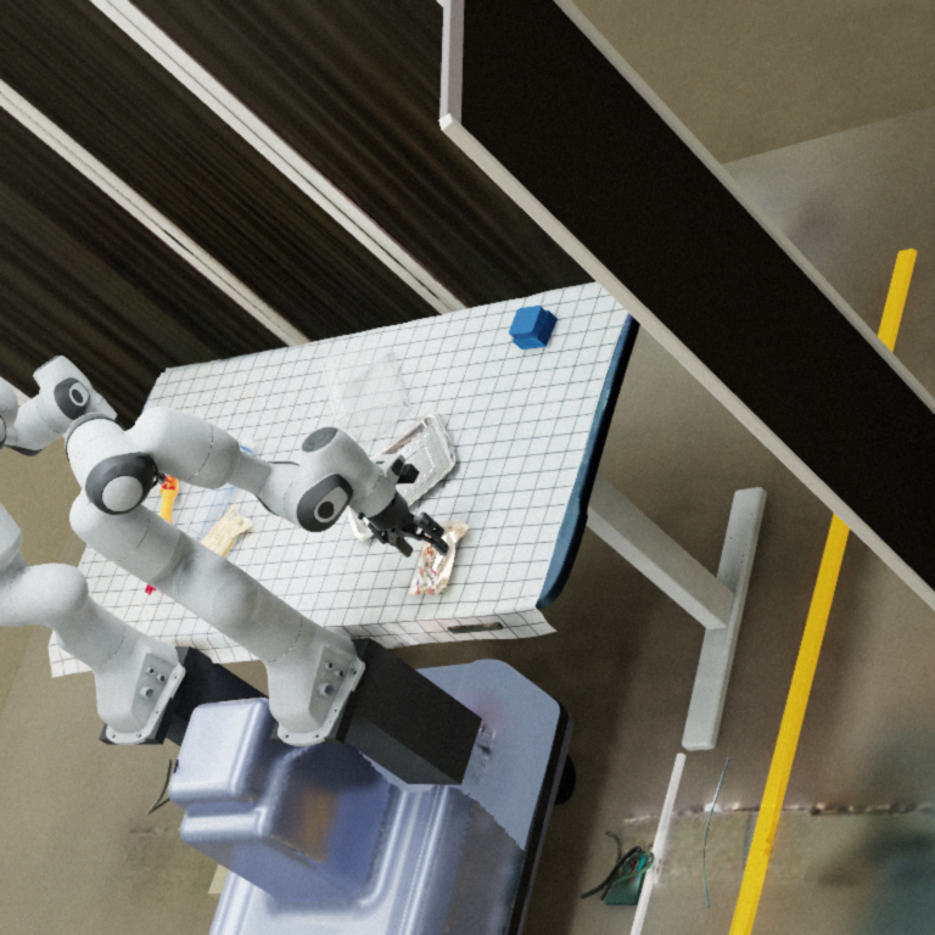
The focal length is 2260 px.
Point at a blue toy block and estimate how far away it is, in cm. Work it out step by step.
Location: (543, 322)
Endpoints: (522, 349), (540, 306)
Size in the image = √((540 - 522)² + (349 - 306)²) = 47 px
Physical size ≈ 9.4 cm
Depth = focal length · physical size / size in the image = 2260 · 9.4 / 47 = 452.0 cm
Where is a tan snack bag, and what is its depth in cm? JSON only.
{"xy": [224, 542], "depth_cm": 457.8}
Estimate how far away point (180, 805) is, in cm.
426.9
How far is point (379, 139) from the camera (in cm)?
486.1
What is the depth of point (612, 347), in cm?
417.5
